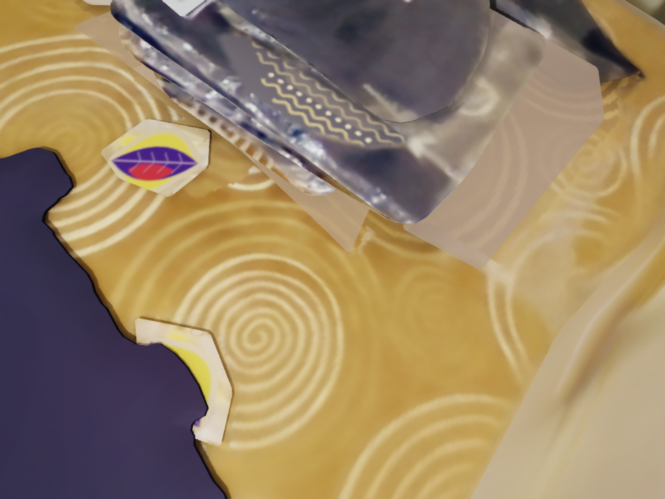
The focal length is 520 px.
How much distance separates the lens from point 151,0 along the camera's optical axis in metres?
0.34

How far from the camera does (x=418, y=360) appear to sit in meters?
0.34

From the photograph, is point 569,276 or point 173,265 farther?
point 569,276

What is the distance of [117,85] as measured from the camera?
1.253ft

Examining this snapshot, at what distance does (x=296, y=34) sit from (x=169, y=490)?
0.936 feet

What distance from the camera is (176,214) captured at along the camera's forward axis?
0.35 meters

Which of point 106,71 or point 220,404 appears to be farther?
point 106,71

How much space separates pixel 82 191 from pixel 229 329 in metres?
0.14

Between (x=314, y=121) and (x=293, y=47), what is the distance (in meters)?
0.05

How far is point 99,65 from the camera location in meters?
0.39

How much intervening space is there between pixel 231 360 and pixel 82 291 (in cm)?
10.1

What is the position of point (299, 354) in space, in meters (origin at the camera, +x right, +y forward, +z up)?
(-0.021, 0.332, -0.067)

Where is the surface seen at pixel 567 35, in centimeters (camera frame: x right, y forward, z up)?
(20.4, 45.1, 18.6)

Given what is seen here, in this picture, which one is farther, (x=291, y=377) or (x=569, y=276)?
(x=569, y=276)

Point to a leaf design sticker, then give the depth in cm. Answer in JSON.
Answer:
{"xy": [176, 162], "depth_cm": 36.5}

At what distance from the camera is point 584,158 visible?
1.419 ft

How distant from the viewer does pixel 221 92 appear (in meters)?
0.33

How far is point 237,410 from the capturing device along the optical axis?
313 millimetres
